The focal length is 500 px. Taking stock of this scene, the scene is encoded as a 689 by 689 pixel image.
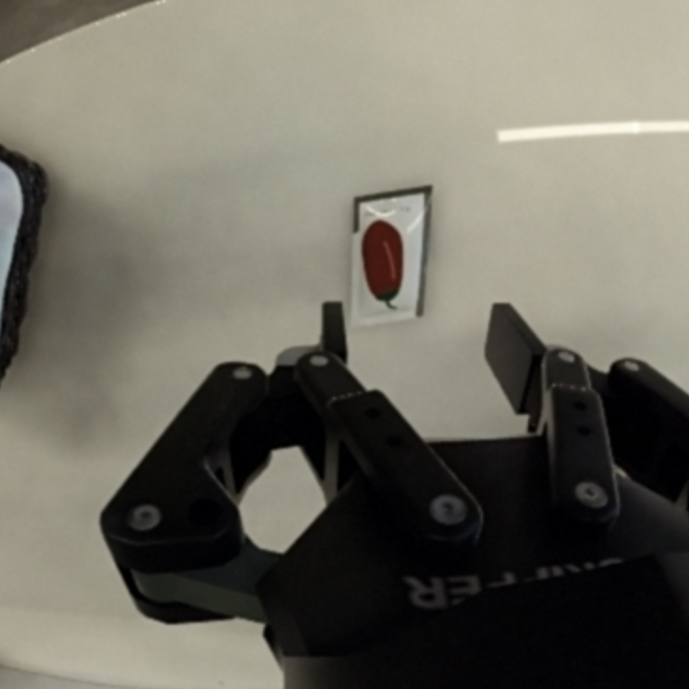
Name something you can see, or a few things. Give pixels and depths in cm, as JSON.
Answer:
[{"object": "small packet", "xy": [385, 220], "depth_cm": 21.7}]

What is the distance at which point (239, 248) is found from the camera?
0.227m

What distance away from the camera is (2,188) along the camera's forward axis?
141 millimetres

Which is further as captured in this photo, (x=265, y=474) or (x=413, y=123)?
(x=265, y=474)

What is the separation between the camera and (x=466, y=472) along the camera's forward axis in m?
0.092

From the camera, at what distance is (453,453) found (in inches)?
3.82

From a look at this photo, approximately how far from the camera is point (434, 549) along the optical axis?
0.071 meters

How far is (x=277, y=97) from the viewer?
7.71 inches

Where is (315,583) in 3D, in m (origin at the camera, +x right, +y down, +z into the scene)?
(-0.004, 0.036, 0.069)

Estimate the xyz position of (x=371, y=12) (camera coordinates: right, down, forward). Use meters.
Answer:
(0.013, -0.139, 0.180)

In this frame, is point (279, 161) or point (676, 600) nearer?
point (676, 600)

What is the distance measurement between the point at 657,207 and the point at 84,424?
346 mm

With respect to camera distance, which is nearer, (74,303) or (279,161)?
(279,161)

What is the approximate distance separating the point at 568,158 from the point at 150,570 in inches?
9.11

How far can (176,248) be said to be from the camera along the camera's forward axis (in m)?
0.226

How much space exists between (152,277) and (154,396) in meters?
0.071

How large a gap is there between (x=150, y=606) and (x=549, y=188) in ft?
0.745

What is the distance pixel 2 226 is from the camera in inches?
5.70
